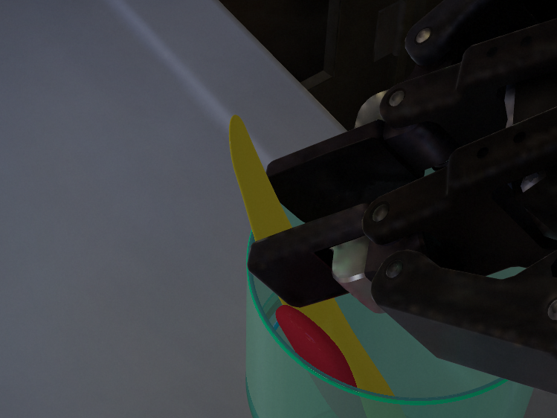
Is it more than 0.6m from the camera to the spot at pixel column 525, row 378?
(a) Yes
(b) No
b

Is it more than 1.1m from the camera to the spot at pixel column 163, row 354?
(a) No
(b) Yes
a

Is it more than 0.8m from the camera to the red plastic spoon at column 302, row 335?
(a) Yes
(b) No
b

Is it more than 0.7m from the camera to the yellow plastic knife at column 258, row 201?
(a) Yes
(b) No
b

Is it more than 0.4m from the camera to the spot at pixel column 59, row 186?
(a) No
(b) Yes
b

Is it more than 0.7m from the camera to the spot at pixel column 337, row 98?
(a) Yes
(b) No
a

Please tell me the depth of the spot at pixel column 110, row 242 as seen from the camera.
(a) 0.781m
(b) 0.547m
b

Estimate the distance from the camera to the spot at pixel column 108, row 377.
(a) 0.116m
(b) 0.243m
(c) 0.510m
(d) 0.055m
c

